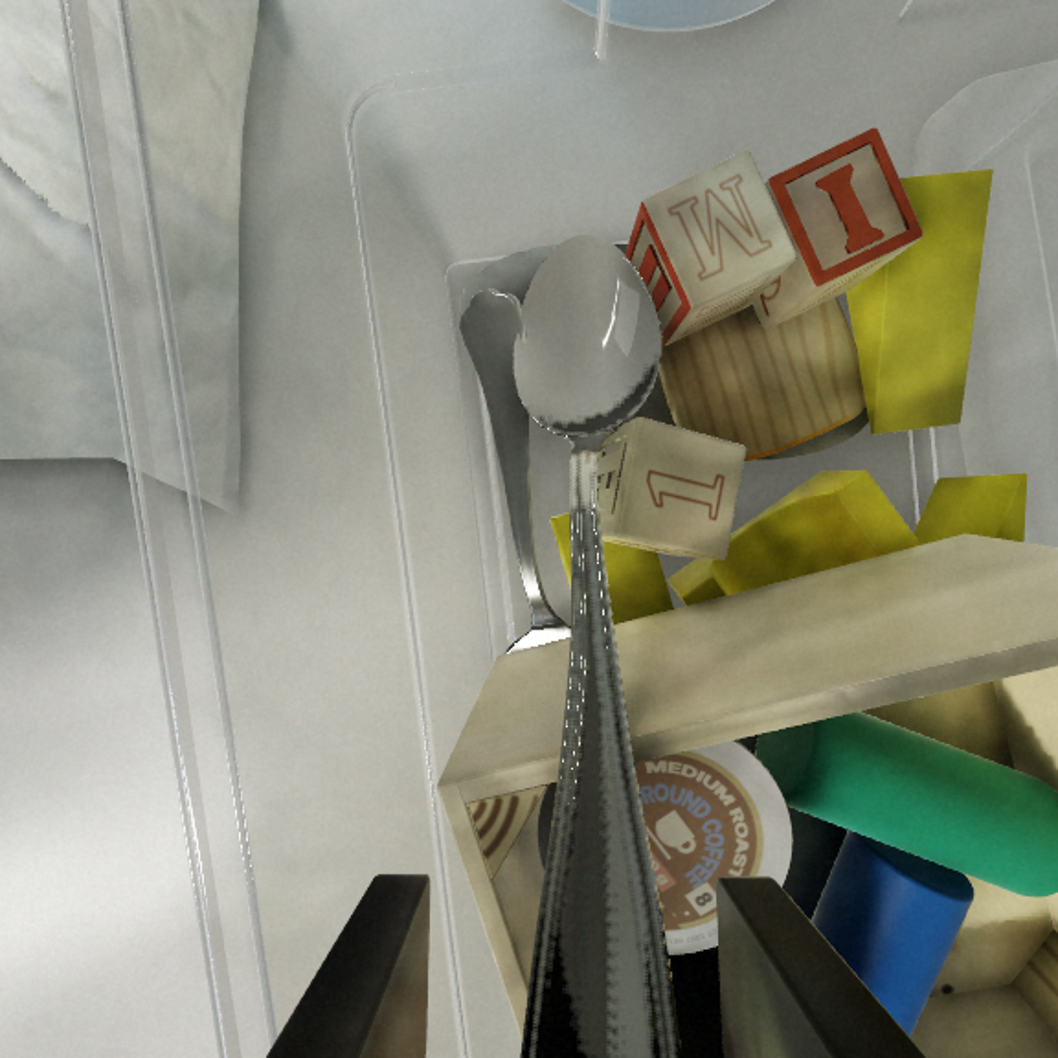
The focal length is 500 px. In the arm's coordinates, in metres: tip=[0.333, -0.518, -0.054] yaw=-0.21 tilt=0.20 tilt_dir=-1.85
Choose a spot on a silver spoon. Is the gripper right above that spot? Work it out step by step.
Silver spoon: at (603, 294)
Where the gripper would land: (572, 929)
Error right in the image ≈ 0.015 m
Error up in the image ≈ 0.123 m
Image right, in the arm's axes = (cos(yaw), sin(yaw)) = (cos(-0.21), sin(-0.21)) = (0.978, -0.208)
Image up, in the arm's axes = (-sin(yaw), cos(yaw)) = (0.208, 0.978)
Move = error right * image right + error up * image up = 0.015 * (0.978, -0.208) + 0.123 * (0.208, 0.978) = (0.040, 0.117) m
Goal = tip + move = (0.333, -0.518) + (0.040, 0.117) = (0.373, -0.401) m
Distance to move = sqrt(0.040^2 + 0.117^2) = 0.124 m
Lined up (within 0.02 m)? 0.124 >= 0.02, so no
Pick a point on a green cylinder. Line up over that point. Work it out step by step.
Green cylinder: at (919, 814)
Where the gripper would land: (572, 929)
Error right in the image ≈ 0.079 m
Error up in the image ≈ -0.011 m, after correcting for the viewing angle (in raw pixels, the point is above the landing spot)
Image right, in the arm's axes = (cos(yaw), sin(yaw)) = (cos(-0.21), sin(-0.21)) = (0.978, -0.208)
Image up, in the arm's axes = (-sin(yaw), cos(yaw)) = (0.208, 0.978)
Move = error right * image right + error up * image up = 0.079 * (0.978, -0.208) + (-0.011) * (0.208, 0.978) = (0.075, -0.027) m
Goal = tip + move = (0.333, -0.518) + (0.075, -0.027) = (0.408, -0.545) m
Distance to move = sqrt(0.075^2 + (-0.027)^2) = 0.080 m
Lined up already (within 0.02 m)? 0.080 >= 0.02, so no
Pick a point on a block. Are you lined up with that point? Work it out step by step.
Block: at (717, 232)
Where the gripper would land: (572, 929)
Error right in the image ≈ 0.040 m
Error up in the image ≈ 0.125 m
Image right, in the arm's axes = (cos(yaw), sin(yaw)) = (cos(-0.21), sin(-0.21)) = (0.978, -0.208)
Image up, in the arm's axes = (-sin(yaw), cos(yaw)) = (0.208, 0.978)
Move = error right * image right + error up * image up = 0.040 * (0.978, -0.208) + 0.125 * (0.208, 0.978) = (0.065, 0.114) m
Goal = tip + move = (0.333, -0.518) + (0.065, 0.114) = (0.398, -0.404) m
Distance to move = sqrt(0.065^2 + 0.114^2) = 0.131 m
Lined up (within 0.02 m)? 0.131 >= 0.02, so no
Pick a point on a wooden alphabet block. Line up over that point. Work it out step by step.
Wooden alphabet block: at (825, 197)
Where the gripper would land: (572, 929)
Error right in the image ≈ 0.068 m
Error up in the image ≈ 0.134 m
Image right, in the arm's axes = (cos(yaw), sin(yaw)) = (cos(-0.21), sin(-0.21)) = (0.978, -0.208)
Image up, in the arm's axes = (-sin(yaw), cos(yaw)) = (0.208, 0.978)
Move = error right * image right + error up * image up = 0.068 * (0.978, -0.208) + 0.134 * (0.208, 0.978) = (0.094, 0.117) m
Goal = tip + move = (0.333, -0.518) + (0.094, 0.117) = (0.427, -0.401) m
Distance to move = sqrt(0.094^2 + 0.117^2) = 0.150 m
Lined up already (within 0.02 m)? 0.150 >= 0.02, so no
